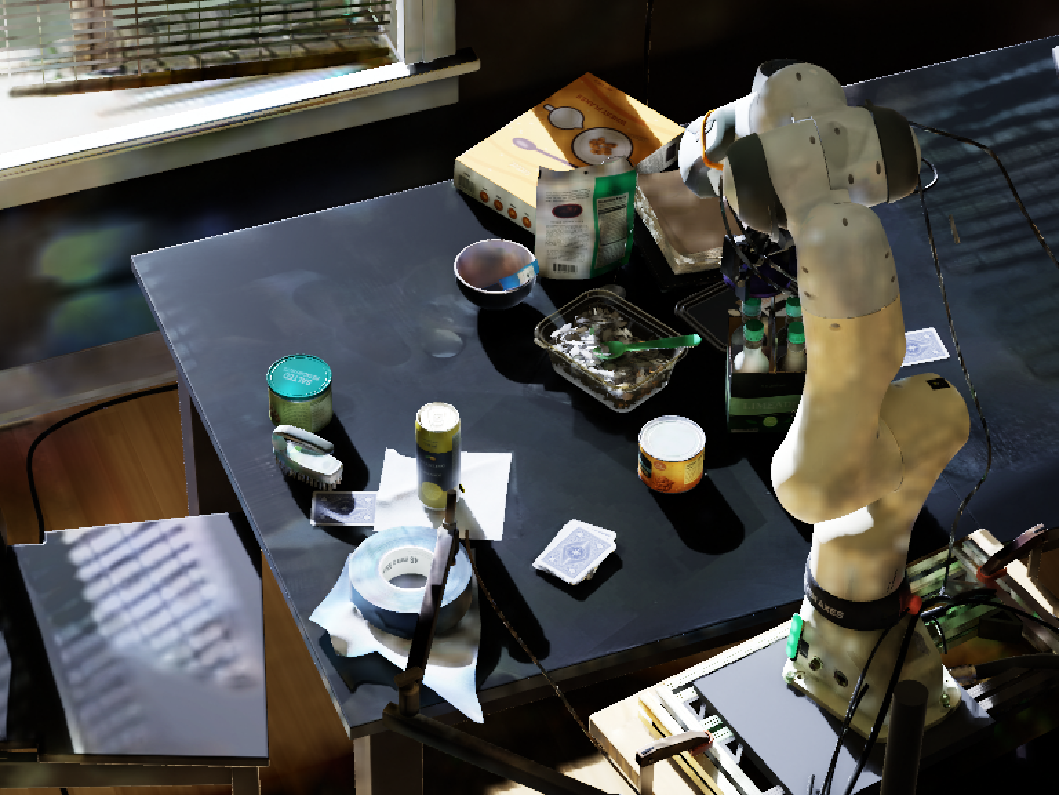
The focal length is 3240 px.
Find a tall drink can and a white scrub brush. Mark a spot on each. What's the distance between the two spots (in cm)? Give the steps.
Tall drink can: at (443, 464), depth ≈ 413.4 cm
White scrub brush: at (312, 460), depth ≈ 422.3 cm
Offset across the image ≈ 17.3 cm
Depth offset = 422.3 - 413.4 = 8.9 cm
Distance = sqrt(offset across the image^2 + depth offset^2) = sqrt(17.3^2 + 8.9^2) = 19.5 cm
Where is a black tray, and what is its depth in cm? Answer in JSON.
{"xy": [694, 278], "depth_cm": 448.5}
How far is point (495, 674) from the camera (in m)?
3.988
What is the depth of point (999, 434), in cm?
431.5
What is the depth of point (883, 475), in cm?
361.1
